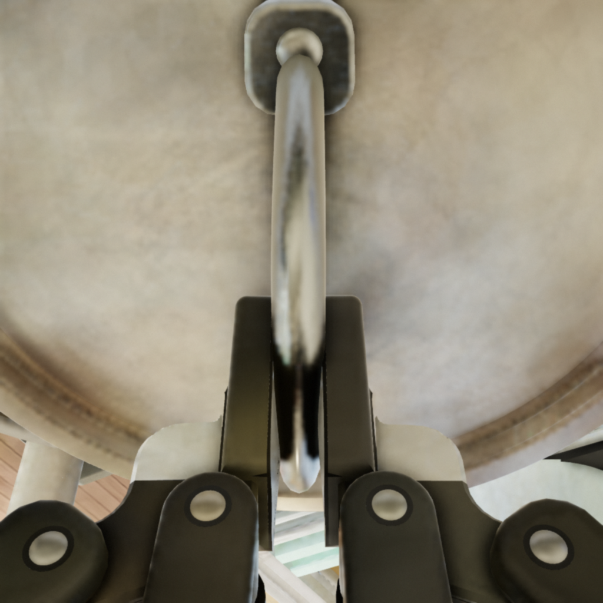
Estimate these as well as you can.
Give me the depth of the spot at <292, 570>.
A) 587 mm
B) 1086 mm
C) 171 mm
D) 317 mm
A)
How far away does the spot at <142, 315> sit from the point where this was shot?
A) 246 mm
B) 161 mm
B)
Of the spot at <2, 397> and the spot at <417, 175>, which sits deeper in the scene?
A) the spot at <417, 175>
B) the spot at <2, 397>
B)
